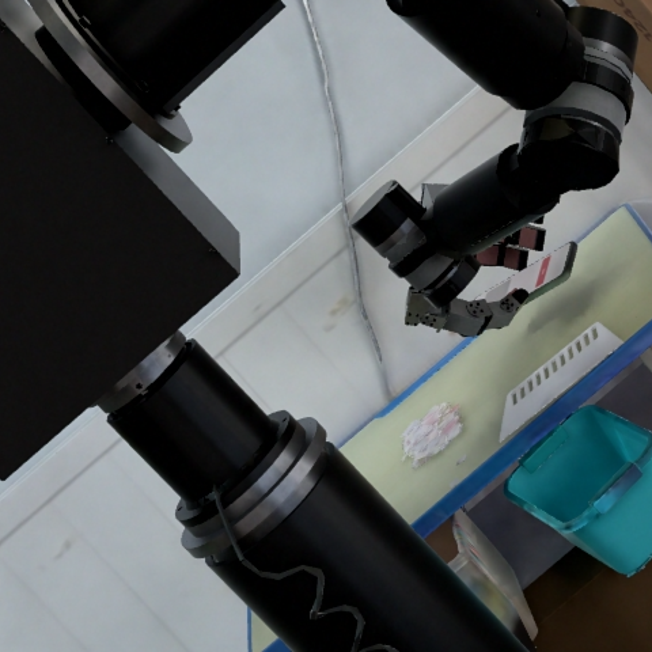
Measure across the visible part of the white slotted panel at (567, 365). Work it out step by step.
Physical size ≈ 16.0 cm
Opposite edges: (502, 419), (611, 331)
Size in pixels = sqrt((611 - 502)^2 + (419 - 331)^2) = 140 px
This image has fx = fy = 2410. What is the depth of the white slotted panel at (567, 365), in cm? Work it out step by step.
Depth = focal length * physical size / size in pixels = 2410 * 16.0 / 140 = 275.4 cm
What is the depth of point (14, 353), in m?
2.183
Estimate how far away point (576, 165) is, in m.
2.328
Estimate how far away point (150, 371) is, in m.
2.239
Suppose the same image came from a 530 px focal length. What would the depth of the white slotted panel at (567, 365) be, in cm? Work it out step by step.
Depth = focal length * physical size / size in pixels = 530 * 16.0 / 140 = 60.6 cm
